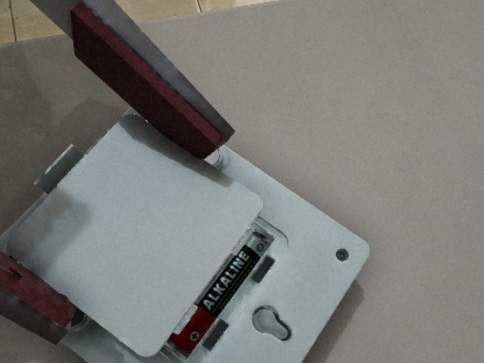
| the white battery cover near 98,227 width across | 6 cm |
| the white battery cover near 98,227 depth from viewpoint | 10 cm |
